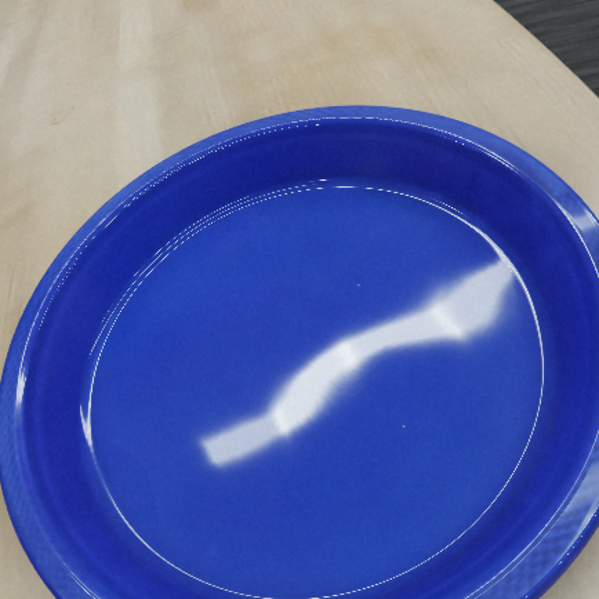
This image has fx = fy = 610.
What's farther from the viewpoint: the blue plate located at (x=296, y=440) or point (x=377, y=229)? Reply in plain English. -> I think point (x=377, y=229).
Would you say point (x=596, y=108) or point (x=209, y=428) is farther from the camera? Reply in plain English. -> Point (x=596, y=108) is the farther one.
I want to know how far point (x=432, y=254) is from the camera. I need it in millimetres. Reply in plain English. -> I'd estimate 222 millimetres.
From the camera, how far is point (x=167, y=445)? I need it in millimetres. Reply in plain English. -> Estimated at 202 millimetres.
